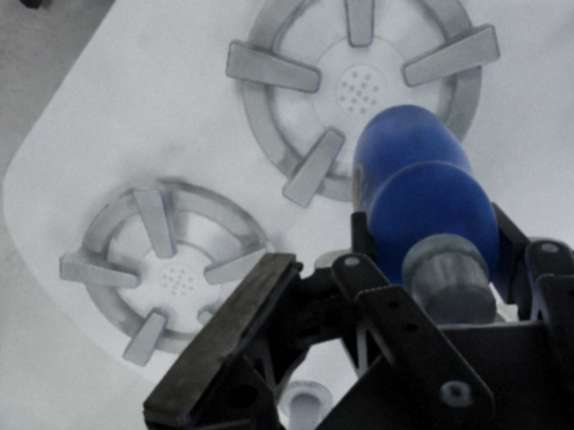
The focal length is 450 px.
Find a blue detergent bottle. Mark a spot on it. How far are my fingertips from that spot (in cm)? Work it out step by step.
Where the fingertips would meet: pixel (420, 229), depth ≈ 17.4 cm
Blue detergent bottle: pixel (433, 183), depth ≈ 14.0 cm
Ahead = object depth - fingertip depth = 14.0 - 17.4 = -3.4 cm
Right of the fingertips ≈ -0.3 cm
Down from the fingertips ≈ -1.3 cm
Straight-line distance = sqrt(ahead^2 + right^2 + down^2) = sqrt((-3.4)^2 + (-0.3)^2 + (-1.3)^2) = 3.7 cm
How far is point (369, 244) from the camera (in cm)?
14.2
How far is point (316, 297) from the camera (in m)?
0.123
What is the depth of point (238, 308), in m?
0.104
